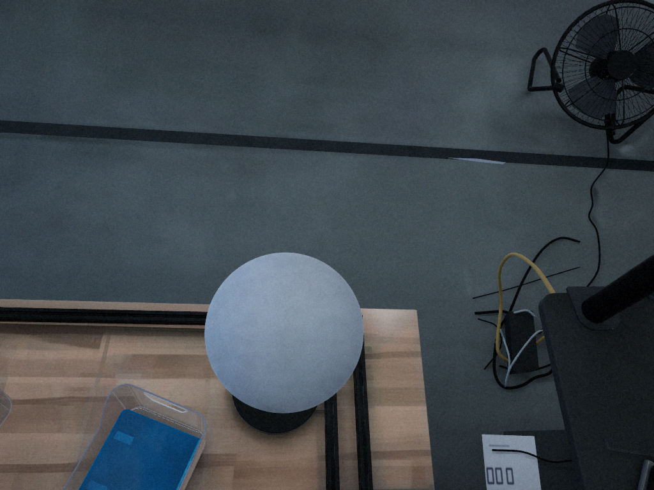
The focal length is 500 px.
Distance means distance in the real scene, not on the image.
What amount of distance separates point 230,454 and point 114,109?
1.723 m

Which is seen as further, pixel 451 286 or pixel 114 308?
pixel 451 286

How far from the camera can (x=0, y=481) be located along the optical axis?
2.511ft

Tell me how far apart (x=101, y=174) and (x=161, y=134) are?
29.3cm

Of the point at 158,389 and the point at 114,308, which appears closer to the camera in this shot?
the point at 158,389

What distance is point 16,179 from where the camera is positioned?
6.142ft

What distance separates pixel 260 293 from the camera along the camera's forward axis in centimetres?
53.9

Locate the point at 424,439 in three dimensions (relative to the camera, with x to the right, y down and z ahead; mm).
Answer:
(170, 340, 874)

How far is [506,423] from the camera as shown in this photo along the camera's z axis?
165.8 centimetres

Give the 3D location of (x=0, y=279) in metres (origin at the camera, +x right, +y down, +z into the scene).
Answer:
(-1.097, 0.115, 1.681)

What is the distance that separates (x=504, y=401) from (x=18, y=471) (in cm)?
143.1

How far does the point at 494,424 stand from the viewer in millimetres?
1652

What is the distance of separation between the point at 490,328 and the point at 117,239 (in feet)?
4.567

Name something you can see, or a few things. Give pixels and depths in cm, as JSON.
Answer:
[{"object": "white globe lamp", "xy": [283, 360], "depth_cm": 52.1}]

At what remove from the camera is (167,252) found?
180.4 centimetres

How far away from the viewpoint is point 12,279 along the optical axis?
1.686m

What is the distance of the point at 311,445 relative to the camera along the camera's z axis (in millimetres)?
846

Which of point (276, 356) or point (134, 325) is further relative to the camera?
point (134, 325)
